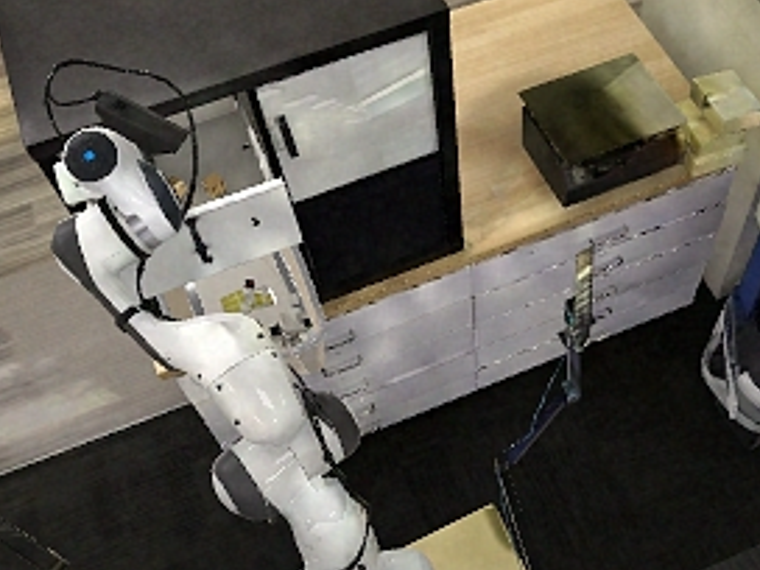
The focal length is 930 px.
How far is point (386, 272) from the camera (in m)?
2.241
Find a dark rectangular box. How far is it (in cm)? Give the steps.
Pixel: (585, 121)
Opposite edges: (542, 129), (659, 86)
Apparent span = sqrt((659 - 542)^2 + (129 - 86)^2) = 125 px
Real span ≈ 32.8 cm
Depth = focal length * real span / apparent span = 930 * 32.8 / 125 = 244.0 cm
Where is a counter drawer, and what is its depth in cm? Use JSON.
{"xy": [697, 252], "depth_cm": 276.0}
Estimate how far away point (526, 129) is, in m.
2.383
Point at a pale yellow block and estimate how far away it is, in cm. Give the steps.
Pixel: (708, 93)
Opposite edges: (706, 75), (746, 128)
Apparent span = sqrt((746 - 706)^2 + (128 - 75)^2) = 66 px
Real span ≈ 17.3 cm
Depth = focal length * real span / apparent span = 930 * 17.3 / 66 = 243.8 cm
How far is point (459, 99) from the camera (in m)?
2.589
